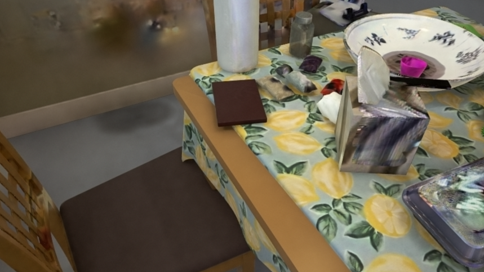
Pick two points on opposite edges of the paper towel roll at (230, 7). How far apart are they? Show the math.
True size ≈ 9.8 cm
Edge pixels: (214, 7), (259, 7)
Size in the image = 259 - 214 = 45 px
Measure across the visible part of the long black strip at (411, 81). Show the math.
True size ≈ 10.5 cm
Edge pixels: (390, 80), (450, 85)
Size in the image = sqrt((450 - 390)^2 + (85 - 80)^2) = 60 px
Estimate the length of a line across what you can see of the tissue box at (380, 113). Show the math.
True size ≈ 15.6 cm
Edge pixels: (339, 105), (428, 124)
Size in the image = sqrt((428 - 339)^2 + (124 - 105)^2) = 91 px
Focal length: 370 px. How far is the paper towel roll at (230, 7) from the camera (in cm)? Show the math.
Depth = focal length * true size / size in the image = 370 * 9.8 / 45 = 80.6 cm
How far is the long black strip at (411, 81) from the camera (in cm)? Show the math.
Depth = focal length * true size / size in the image = 370 * 10.5 / 60 = 64.8 cm
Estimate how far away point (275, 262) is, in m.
0.774
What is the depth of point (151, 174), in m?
1.052
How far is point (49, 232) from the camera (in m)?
0.854
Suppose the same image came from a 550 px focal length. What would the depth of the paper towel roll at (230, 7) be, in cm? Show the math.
Depth = focal length * true size / size in the image = 550 * 9.8 / 45 = 119.8 cm
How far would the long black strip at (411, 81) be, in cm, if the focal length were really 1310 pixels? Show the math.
Depth = focal length * true size / size in the image = 1310 * 10.5 / 60 = 229.2 cm
